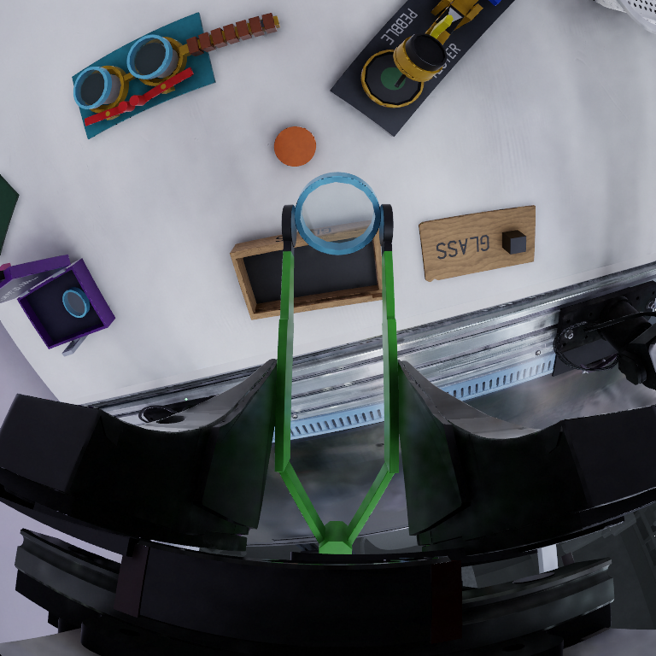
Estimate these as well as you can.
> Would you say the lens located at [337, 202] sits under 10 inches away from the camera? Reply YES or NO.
YES.
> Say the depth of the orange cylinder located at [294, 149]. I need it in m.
0.258 metres.
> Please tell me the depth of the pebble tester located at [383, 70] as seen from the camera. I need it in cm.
20.8 centimetres.
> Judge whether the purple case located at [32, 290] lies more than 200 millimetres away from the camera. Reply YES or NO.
YES.
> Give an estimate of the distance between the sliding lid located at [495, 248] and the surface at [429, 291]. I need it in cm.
8.8 centimetres.
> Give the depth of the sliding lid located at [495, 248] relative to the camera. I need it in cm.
32.3 centimetres.
